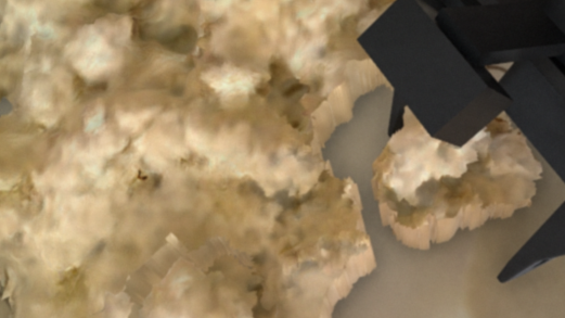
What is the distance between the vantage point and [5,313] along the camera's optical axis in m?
0.401

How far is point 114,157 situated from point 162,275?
6.0 cm

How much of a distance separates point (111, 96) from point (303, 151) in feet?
0.343

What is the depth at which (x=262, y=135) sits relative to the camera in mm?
374

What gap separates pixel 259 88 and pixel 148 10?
9.3 centimetres

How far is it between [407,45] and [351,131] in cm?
16.5

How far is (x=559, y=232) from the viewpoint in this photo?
296 mm

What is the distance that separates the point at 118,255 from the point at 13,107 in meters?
0.121

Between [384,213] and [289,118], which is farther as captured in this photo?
[289,118]

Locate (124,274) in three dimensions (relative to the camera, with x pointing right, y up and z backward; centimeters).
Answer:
(-7.4, -5.4, -36.9)

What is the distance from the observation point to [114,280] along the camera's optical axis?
1.211 ft

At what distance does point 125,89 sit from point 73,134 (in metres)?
0.035

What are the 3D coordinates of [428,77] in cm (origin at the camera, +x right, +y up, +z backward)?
(4.4, 2.4, -23.9)

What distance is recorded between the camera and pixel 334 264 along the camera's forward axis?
339 mm

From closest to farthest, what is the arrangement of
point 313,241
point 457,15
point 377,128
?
point 457,15, point 313,241, point 377,128

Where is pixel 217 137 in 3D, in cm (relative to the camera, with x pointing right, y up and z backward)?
(-3.0, 1.0, -37.0)

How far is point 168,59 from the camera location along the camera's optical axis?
0.412 metres

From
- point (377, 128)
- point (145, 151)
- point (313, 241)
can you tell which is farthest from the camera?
point (377, 128)

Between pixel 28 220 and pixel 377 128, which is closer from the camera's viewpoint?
pixel 28 220

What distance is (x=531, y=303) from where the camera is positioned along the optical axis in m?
0.357

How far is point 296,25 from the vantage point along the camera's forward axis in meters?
0.394

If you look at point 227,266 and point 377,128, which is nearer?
point 227,266

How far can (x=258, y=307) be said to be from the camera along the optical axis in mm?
358
